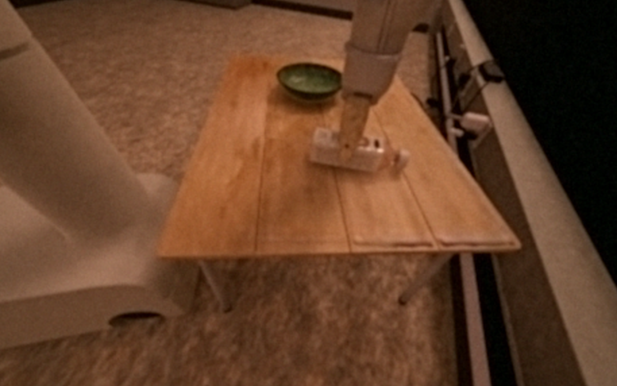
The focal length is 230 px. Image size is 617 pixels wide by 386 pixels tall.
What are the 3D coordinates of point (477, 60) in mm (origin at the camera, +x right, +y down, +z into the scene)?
(796, -629, 1107)

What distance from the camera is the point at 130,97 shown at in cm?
142.6

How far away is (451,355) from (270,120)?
0.84m

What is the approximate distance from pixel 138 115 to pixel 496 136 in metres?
1.70

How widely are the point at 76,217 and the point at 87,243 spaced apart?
0.285ft

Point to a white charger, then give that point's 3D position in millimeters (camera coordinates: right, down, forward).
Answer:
(479,122), at (549, -227, 750)

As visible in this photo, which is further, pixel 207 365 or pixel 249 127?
pixel 207 365

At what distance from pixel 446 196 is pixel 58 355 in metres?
1.04

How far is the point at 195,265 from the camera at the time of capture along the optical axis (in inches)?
27.79

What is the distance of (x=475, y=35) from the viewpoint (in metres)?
1.39

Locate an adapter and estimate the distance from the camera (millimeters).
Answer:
(494, 72), 935 millimeters

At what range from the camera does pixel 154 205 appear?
0.58 meters

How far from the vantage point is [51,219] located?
1.370 feet

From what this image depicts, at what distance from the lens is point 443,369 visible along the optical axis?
2.141 ft

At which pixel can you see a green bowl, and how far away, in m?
[294,80], 0.715 m

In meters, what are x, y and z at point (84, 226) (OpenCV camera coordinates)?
(-0.447, 0.066, 0.441)

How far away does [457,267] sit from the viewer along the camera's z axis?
856 mm

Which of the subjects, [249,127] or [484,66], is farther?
[484,66]

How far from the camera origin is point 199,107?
1418 mm

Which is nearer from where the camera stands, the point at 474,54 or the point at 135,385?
the point at 135,385
